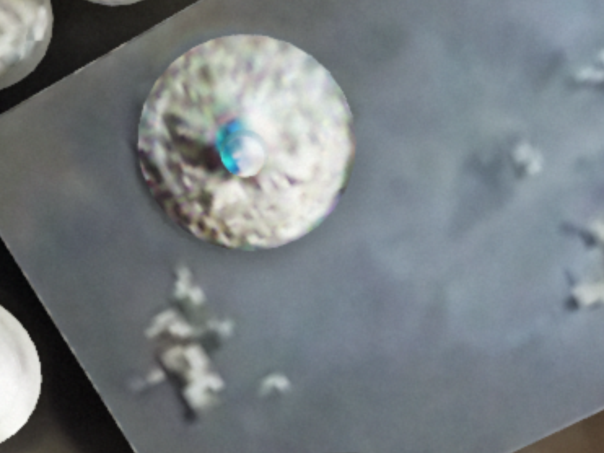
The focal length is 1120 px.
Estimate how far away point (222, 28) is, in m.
0.144
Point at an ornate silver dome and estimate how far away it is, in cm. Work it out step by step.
Location: (254, 105)
Opposite edges: (138, 142), (356, 142)
Apparent size = 356 - 138 = 218 px
Real size ≈ 2.8 cm
Depth = focal length × real size / apparent size = 1120 × 2.8 / 218 = 14.4 cm
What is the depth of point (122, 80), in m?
0.146
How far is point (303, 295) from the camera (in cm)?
15.5
